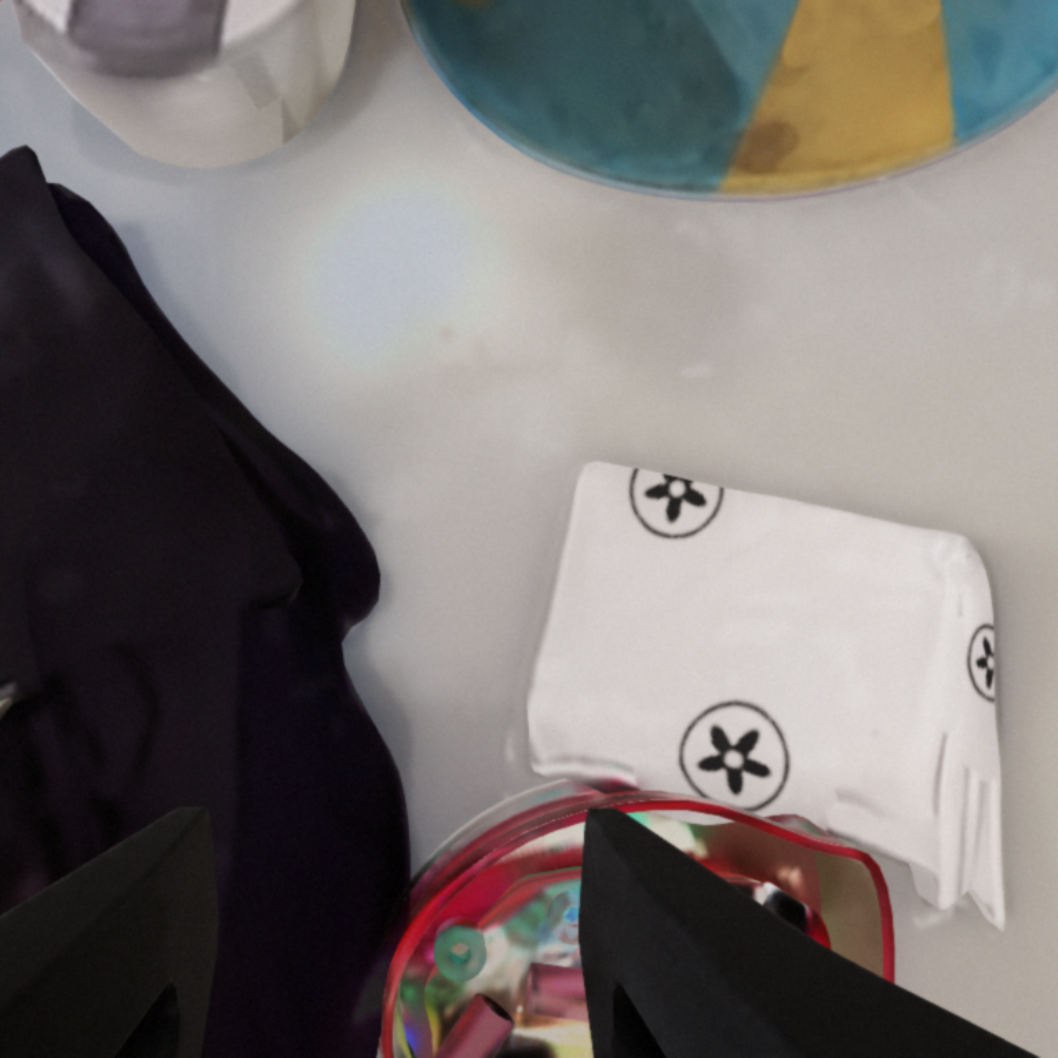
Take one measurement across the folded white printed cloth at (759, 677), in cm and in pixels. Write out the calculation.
Physical span ≈ 12.9 cm
Edge pixels: (542, 625), (997, 735)
Apparent span = sqrt((997 - 542)^2 + (735 - 625)^2) = 468 px
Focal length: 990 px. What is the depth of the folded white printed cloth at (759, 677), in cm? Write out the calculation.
Depth = focal length * physical span / apparent span = 990 * 12.9 / 468 = 27.3 cm
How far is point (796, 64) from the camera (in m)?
0.308
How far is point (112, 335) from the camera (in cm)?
24.9
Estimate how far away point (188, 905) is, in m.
0.078
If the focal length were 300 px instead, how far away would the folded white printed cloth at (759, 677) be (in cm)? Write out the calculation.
Depth = focal length * physical span / apparent span = 300 * 12.9 / 468 = 8.3 cm
